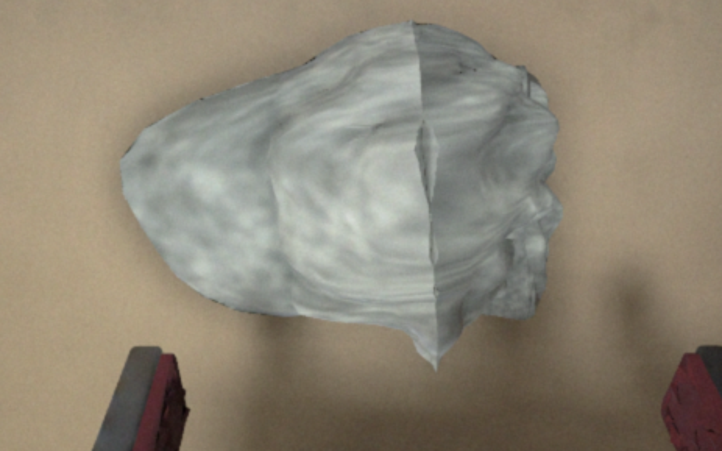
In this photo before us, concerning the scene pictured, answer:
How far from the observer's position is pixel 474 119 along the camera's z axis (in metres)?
0.138

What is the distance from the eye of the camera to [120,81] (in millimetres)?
177

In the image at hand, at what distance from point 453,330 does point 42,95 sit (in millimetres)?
117

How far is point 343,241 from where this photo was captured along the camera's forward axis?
0.153 m

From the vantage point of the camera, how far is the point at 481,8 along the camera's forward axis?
0.181m

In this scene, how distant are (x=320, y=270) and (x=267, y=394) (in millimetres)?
57

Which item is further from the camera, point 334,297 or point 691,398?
point 334,297

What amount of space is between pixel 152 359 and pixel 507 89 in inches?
3.47

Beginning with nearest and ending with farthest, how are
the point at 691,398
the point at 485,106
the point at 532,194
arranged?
the point at 691,398
the point at 485,106
the point at 532,194

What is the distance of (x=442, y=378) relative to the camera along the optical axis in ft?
0.655

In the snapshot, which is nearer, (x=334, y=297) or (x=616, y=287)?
(x=334, y=297)

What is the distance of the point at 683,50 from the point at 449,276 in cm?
9.8

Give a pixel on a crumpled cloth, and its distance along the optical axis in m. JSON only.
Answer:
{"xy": [368, 175], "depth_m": 0.142}

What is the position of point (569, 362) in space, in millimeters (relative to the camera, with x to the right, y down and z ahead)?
(60, 40, 202)

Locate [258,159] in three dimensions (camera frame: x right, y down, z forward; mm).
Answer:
(-25, -16, 167)

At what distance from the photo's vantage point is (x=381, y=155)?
0.139 m

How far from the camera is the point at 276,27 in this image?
0.582 ft

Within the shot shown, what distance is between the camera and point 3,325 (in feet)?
0.612
